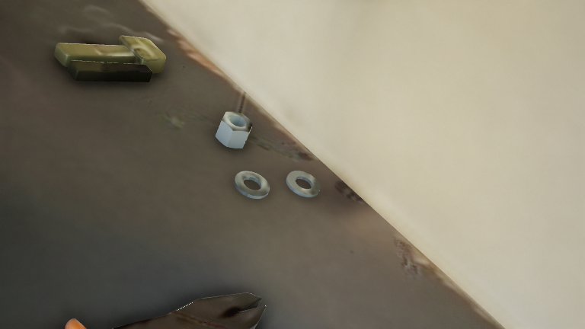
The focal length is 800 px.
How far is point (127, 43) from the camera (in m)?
0.55
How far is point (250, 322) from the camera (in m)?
0.40
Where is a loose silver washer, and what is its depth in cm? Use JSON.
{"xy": [314, 183], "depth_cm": 52.5}
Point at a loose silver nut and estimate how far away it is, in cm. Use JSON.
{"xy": [238, 134], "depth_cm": 51.7}
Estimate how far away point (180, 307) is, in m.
0.39
